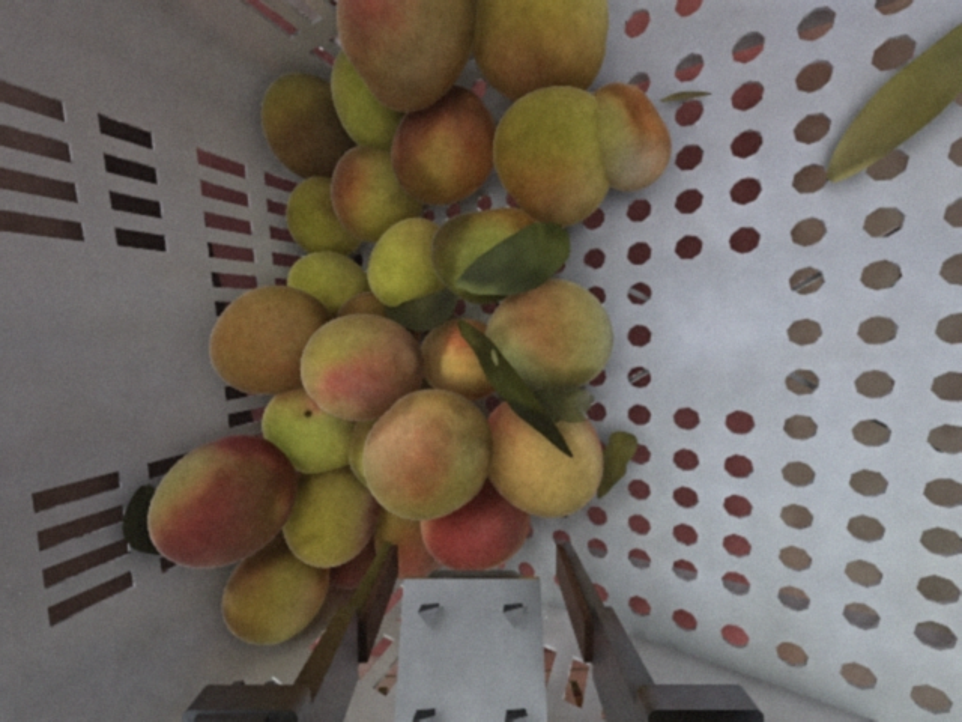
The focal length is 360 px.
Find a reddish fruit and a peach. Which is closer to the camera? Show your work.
Reddish fruit: pixel (256, 482), depth ~ 16.8 cm
Peach: pixel (546, 130), depth ~ 14.4 cm
Depths: 14.4 < 16.8
Closer to the camera: peach
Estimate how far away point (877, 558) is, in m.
0.144
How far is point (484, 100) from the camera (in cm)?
20.5
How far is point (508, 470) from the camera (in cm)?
15.7
